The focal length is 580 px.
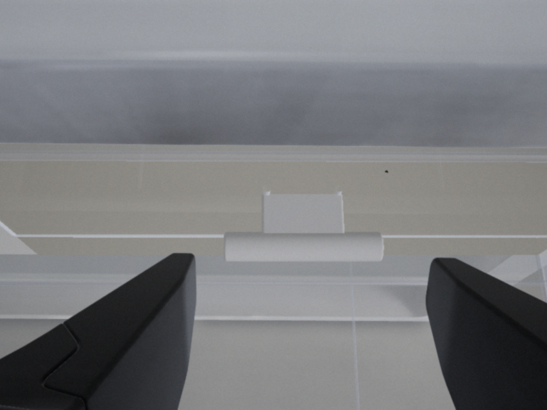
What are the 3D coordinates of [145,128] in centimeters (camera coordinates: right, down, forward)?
(-1.5, -0.9, 6.8)

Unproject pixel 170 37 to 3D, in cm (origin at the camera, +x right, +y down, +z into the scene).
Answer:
(-1.0, -1.6, 5.7)

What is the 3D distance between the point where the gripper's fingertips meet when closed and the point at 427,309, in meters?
0.02

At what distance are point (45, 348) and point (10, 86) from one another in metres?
0.03

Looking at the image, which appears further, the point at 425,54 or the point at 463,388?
the point at 463,388

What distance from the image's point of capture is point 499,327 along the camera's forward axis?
0.08 metres

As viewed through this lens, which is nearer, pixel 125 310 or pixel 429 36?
pixel 429 36

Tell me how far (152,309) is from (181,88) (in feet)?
0.11

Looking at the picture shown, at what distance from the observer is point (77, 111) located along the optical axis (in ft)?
0.21

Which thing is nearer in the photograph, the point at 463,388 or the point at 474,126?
the point at 474,126

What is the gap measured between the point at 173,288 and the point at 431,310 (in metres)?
0.05

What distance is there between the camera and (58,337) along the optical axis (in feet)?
0.23

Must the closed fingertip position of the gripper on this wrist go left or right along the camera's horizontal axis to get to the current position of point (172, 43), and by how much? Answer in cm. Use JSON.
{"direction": "left", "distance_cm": 1.7}

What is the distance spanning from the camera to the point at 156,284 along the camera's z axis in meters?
0.09

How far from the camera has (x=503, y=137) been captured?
70 mm

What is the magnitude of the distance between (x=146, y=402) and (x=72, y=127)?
0.04 meters

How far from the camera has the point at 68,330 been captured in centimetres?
7.1

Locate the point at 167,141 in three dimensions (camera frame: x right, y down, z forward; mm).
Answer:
(-13, -8, 71)

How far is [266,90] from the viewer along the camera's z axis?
6.0cm

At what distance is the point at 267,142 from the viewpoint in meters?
0.07

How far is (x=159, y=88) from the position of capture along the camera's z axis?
0.06 metres

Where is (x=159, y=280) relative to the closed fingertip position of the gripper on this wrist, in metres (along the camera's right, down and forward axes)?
(-0.025, -0.003, -0.020)

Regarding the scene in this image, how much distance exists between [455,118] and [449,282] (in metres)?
0.04
